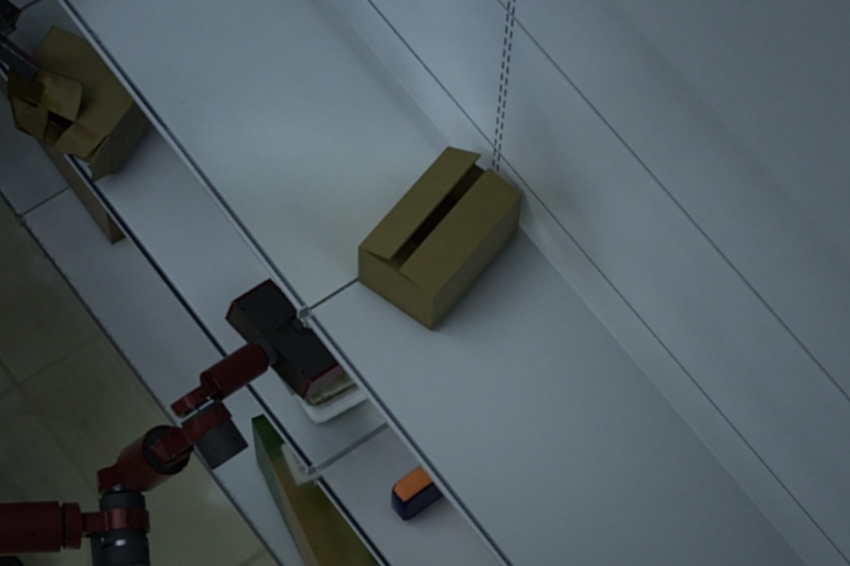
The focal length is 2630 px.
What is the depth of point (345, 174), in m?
3.37
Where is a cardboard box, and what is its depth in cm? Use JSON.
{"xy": [473, 200], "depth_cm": 323.8}
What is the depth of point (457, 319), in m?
3.28
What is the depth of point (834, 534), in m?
3.02
